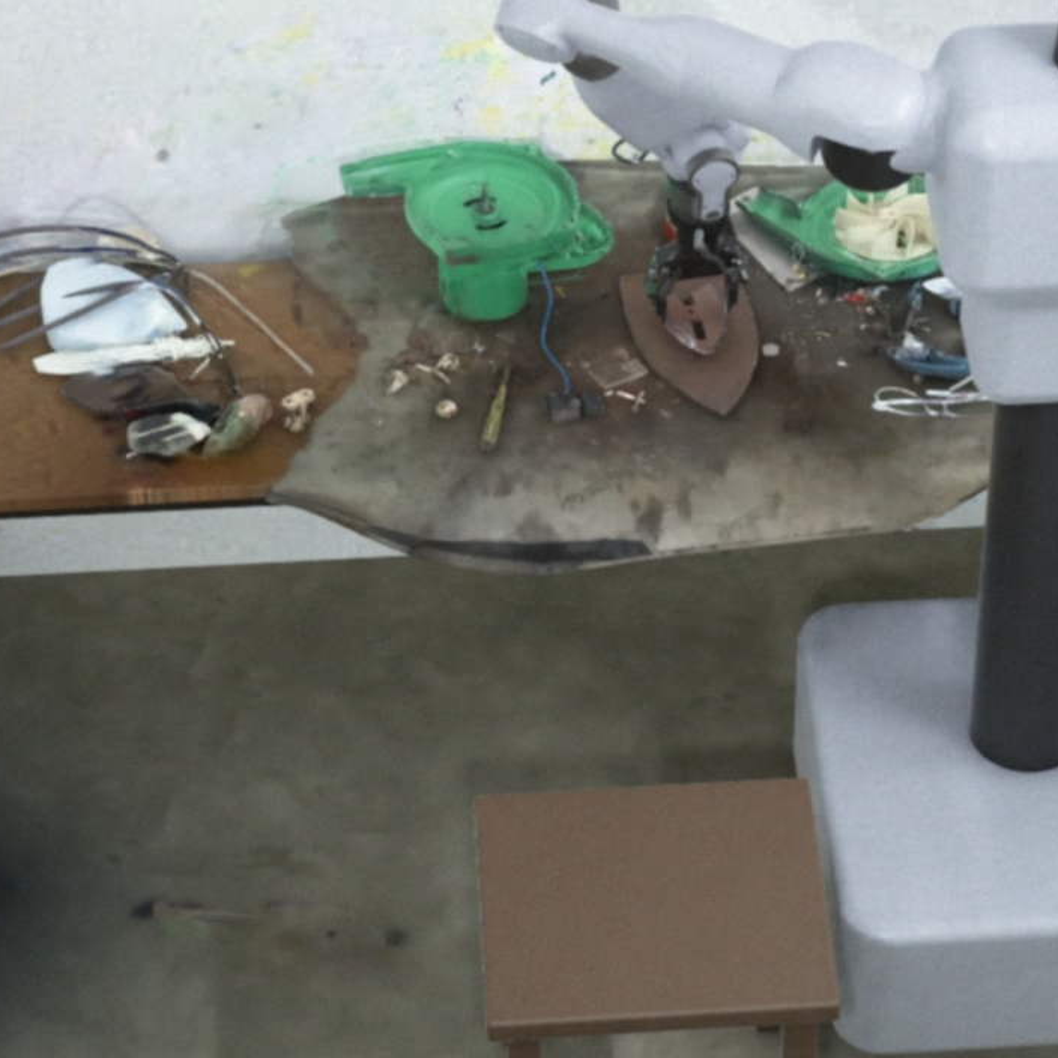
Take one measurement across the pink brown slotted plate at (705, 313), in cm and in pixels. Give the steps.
True span: about 6.8 cm
Edges: (669, 330), (724, 314)
Apparent span = sqrt((724 - 669)^2 + (330 - 314)^2) = 57 px
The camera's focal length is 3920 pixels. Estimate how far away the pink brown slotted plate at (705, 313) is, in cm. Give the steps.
Depth = focal length * true span / apparent span = 3920 * 6.8 / 57 = 467.6 cm
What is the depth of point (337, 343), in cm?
442.3
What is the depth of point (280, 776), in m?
4.69
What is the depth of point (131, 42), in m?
4.41
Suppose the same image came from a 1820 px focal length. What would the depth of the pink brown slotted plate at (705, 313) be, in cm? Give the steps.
Depth = focal length * true span / apparent span = 1820 * 6.8 / 57 = 217.1 cm
